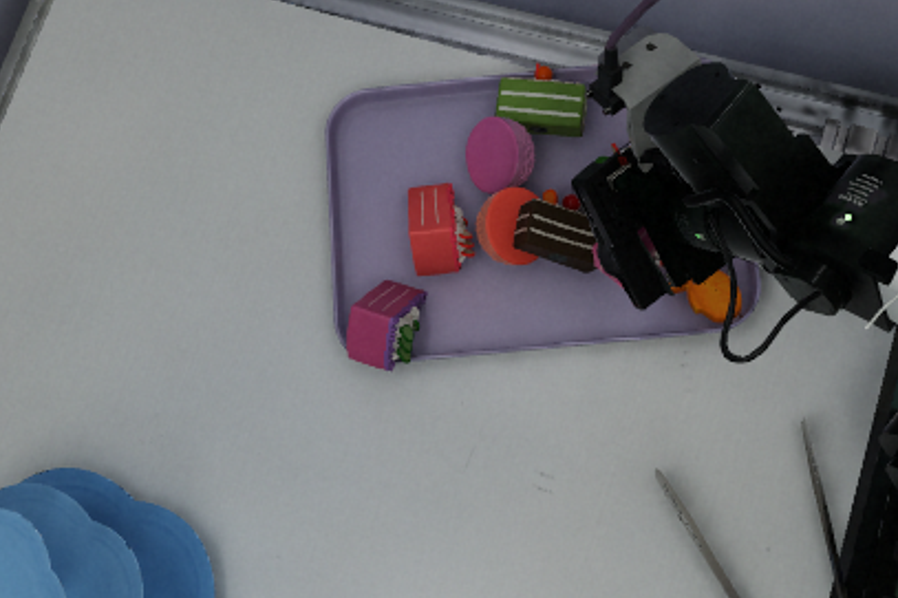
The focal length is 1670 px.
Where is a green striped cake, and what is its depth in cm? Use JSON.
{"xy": [561, 109], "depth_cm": 124.6}
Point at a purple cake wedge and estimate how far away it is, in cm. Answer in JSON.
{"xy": [385, 305], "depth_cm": 119.3}
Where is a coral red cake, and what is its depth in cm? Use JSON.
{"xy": [426, 215], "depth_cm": 122.4}
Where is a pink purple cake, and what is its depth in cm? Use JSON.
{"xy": [493, 164], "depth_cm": 123.4}
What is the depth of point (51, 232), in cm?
128.5
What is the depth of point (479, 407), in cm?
121.3
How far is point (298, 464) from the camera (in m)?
1.211
